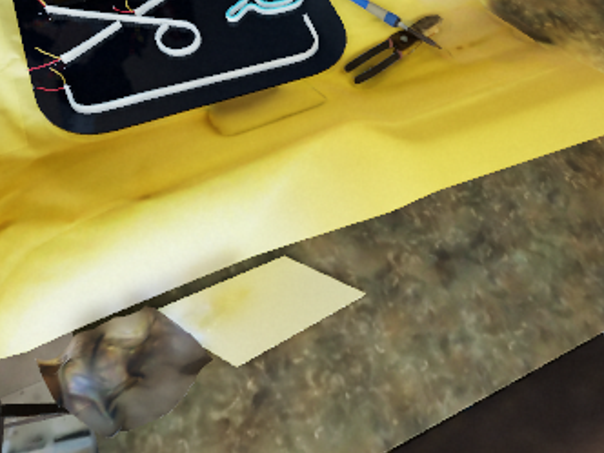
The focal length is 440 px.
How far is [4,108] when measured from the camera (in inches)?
27.15

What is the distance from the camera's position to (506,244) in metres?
0.633

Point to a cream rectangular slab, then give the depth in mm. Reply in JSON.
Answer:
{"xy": [299, 299], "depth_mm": 590}

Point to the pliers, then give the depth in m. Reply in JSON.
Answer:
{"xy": [406, 40], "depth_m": 0.757}

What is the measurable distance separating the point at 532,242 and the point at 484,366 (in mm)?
198

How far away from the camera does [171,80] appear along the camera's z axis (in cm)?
71.0

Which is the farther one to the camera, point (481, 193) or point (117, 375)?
point (481, 193)

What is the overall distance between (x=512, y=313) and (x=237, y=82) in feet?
1.767

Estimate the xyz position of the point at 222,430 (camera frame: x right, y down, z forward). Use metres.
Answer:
(-0.088, 0.234, 0.536)

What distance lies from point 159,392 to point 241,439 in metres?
0.109

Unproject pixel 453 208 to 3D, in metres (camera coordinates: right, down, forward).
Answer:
(0.231, -0.028, 0.651)

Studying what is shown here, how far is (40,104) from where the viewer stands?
2.244 feet

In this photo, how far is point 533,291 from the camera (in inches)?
23.95

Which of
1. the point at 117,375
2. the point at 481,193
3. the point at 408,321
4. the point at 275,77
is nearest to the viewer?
the point at 117,375

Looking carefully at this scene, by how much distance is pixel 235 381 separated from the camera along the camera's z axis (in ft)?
1.824

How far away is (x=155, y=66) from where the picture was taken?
719mm

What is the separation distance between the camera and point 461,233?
0.637 metres

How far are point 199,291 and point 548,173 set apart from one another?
1.833 feet

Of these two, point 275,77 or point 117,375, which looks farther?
point 275,77
